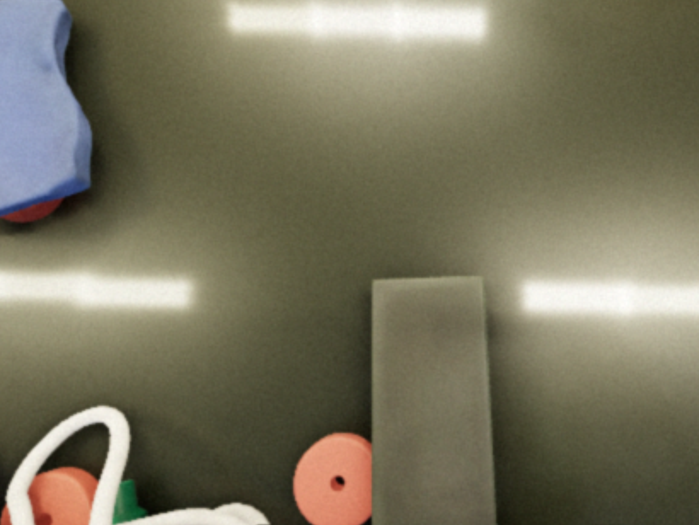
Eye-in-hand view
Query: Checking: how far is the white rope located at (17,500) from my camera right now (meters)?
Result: 0.221 m
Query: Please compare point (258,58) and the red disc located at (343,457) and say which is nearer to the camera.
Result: The red disc located at (343,457)
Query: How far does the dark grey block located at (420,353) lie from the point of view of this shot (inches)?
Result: 7.7 in
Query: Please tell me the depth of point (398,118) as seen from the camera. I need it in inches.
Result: 9.5 in
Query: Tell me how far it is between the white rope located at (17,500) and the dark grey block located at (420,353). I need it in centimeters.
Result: 16.3 cm
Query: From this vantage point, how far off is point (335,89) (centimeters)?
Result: 25.1 cm
